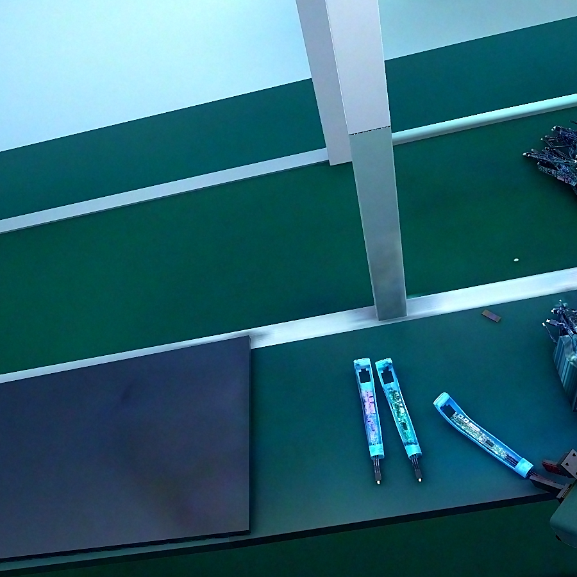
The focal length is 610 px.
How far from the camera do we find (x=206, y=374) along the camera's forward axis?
42.22 inches

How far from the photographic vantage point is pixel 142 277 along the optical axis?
128.3cm

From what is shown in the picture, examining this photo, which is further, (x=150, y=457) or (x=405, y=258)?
(x=405, y=258)

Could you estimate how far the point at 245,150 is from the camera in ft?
4.811

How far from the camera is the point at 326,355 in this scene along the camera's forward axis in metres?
1.059

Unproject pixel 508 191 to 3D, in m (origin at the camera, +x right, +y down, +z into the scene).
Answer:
(0.433, -0.192, 1.211)

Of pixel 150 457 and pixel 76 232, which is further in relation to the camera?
pixel 76 232

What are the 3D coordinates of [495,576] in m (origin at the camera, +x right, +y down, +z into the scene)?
(0.515, 0.718, 1.507)

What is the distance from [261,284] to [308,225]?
172mm

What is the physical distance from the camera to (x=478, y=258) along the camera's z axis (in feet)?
3.689

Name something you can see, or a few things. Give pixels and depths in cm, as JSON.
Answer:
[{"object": "dark grey mat", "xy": [175, 429], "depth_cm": 101.6}, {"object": "green circuit board", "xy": [456, 419], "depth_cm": 92.1}, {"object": "grey metal post", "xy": [390, 285], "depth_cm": 100.7}, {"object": "blue housing", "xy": [442, 399], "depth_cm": 91.8}]

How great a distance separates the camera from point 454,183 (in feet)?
4.126

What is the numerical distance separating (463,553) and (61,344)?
1.115 meters

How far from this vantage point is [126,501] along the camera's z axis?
3.130 feet

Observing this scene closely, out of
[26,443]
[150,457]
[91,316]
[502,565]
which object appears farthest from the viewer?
[502,565]

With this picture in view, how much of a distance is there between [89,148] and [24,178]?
18.0 cm

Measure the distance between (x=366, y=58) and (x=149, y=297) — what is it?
0.712 m

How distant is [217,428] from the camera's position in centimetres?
100.0
